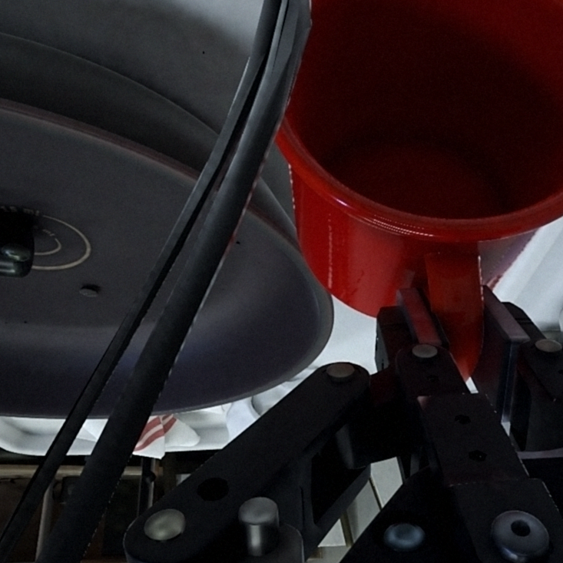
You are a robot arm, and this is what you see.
- distance to pixel (190,130) minus distance to pixel (286,420): 0.11 m.
- Euclidean distance pixel (280,269) to pixel (231,409): 0.21 m.
- real distance pixel (286,420) to pixel (349,180): 0.14 m.
